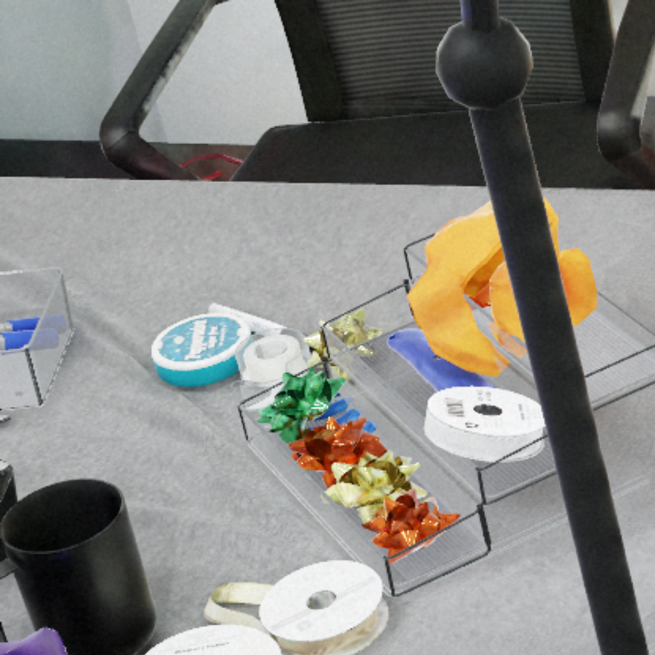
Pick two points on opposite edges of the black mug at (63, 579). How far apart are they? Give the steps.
True size: about 8.0 cm
Edges: (20, 592), (141, 558)
Size in the image = sqrt((141 - 20)^2 + (592 - 558)^2) = 126 px
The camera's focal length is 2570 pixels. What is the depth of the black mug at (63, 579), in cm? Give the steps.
Depth = focal length * true size / size in the image = 2570 * 8.0 / 126 = 163.2 cm
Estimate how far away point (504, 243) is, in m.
1.138
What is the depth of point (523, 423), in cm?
171.6
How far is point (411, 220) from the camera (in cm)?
214.3
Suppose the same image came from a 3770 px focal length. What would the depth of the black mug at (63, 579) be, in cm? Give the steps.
Depth = focal length * true size / size in the image = 3770 * 8.0 / 126 = 239.4 cm
